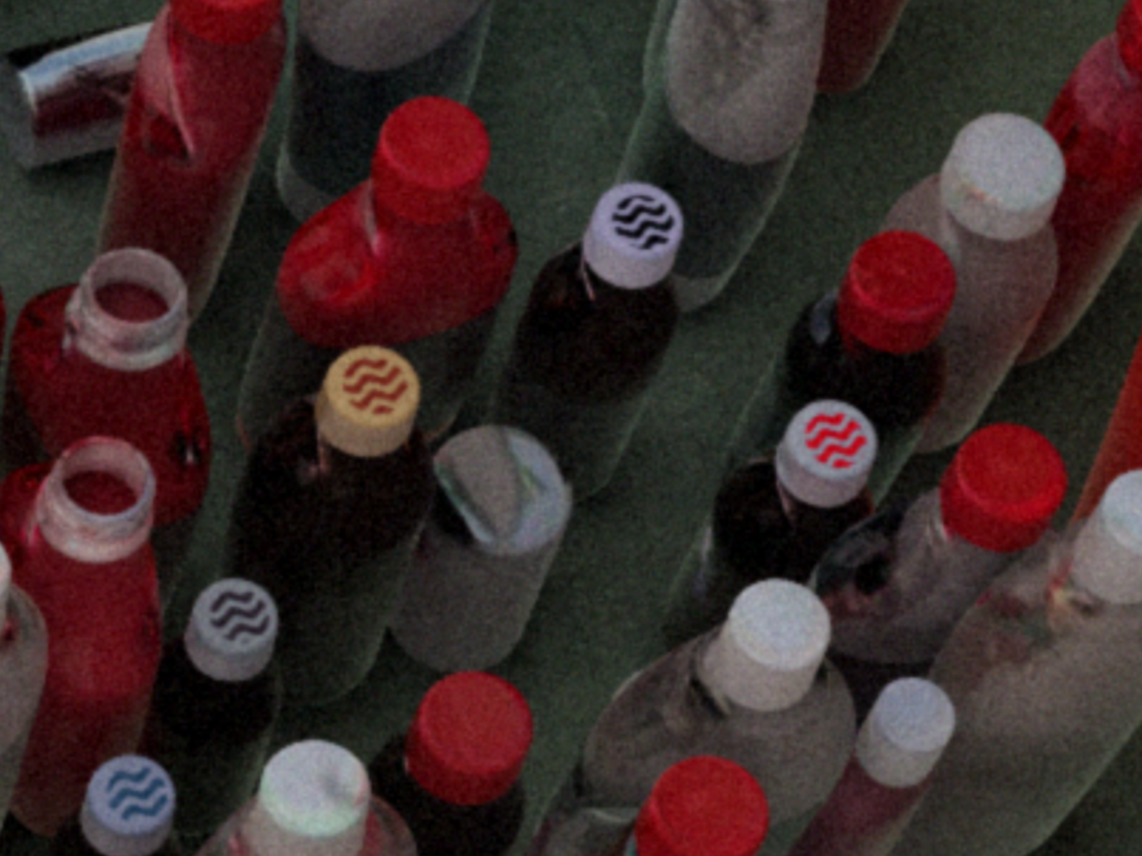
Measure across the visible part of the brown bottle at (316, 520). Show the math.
Actual span ≈ 5.2 cm
Edges: (235, 491), (413, 555)
Span in pixels = √((413 − 235)² + (555 − 491)²) = 189 px
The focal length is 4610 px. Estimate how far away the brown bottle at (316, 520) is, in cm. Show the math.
Distance from the camera = focal length × actual span / span in pixels = 4610 × 5.2 / 189 = 126.8 cm
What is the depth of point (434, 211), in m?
1.257
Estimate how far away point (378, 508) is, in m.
1.239
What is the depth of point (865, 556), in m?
1.266
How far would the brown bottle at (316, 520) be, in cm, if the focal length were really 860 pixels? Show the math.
Distance from the camera = focal length × actual span / span in pixels = 860 × 5.2 / 189 = 23.7 cm
